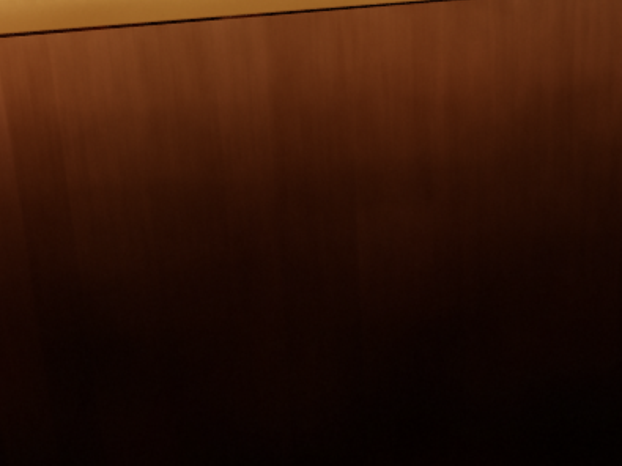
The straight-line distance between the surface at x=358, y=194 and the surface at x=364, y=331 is 9.1 cm.
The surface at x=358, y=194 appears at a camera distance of 69.6 cm.
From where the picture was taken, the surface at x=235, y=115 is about 67.0 cm away.
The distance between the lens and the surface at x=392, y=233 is 70.7 cm.
